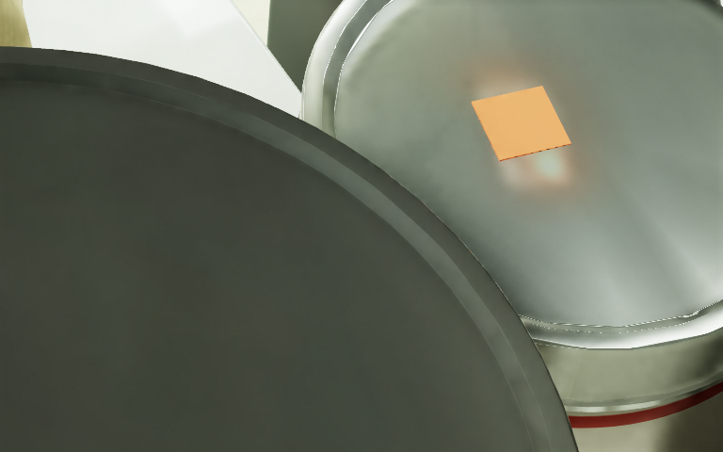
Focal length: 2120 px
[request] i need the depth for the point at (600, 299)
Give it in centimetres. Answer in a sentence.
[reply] The depth of the point at (600, 299) is 32.9 centimetres.
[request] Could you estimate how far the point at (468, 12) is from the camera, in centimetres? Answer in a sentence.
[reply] The estimated depth of the point at (468, 12) from the camera is 36.3 centimetres.
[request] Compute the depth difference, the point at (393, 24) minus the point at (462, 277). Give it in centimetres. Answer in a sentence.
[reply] Taking the point at (462, 277) as the reference, the point at (393, 24) is farther away by 6.1 centimetres.
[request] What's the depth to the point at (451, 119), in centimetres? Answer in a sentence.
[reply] From where the picture was taken, the point at (451, 119) is about 34.8 centimetres away.
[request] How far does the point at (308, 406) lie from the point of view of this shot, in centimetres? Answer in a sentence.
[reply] The point at (308, 406) lies at roughly 28.6 centimetres from the camera.
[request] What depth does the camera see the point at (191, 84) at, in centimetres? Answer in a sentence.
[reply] From the lens, the point at (191, 84) is about 31.5 centimetres away.
